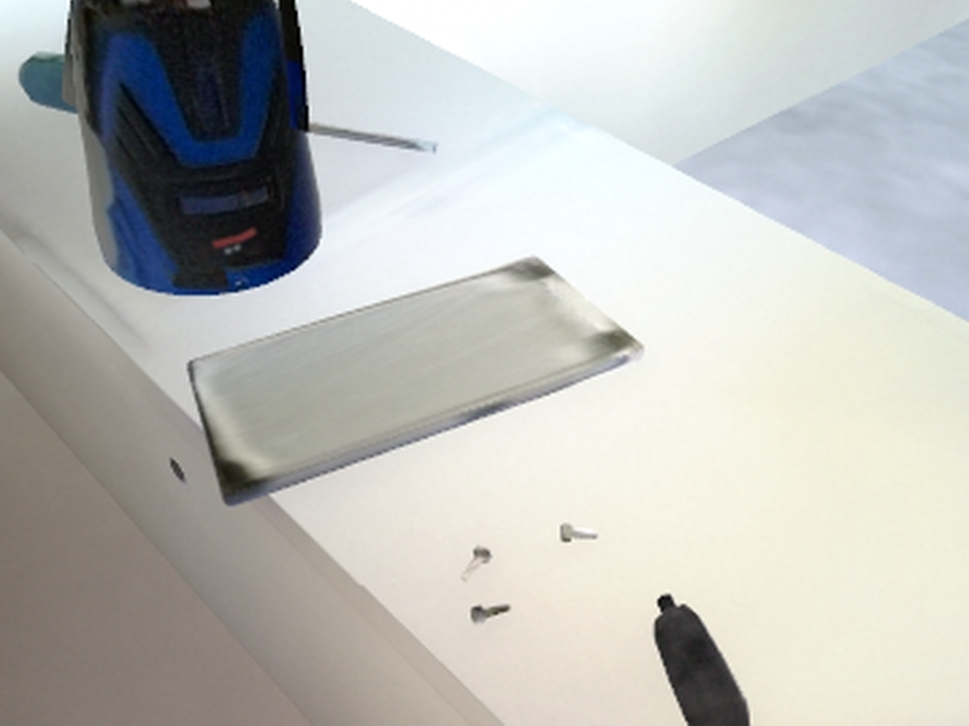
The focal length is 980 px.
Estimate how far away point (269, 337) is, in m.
0.390
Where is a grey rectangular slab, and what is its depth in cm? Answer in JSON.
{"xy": [388, 388], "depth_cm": 37.3}
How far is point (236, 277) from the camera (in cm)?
41.9
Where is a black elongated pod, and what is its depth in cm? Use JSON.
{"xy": [686, 637], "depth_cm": 29.1}
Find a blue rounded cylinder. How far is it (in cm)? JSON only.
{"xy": [215, 44], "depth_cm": 36.6}
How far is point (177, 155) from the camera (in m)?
0.381
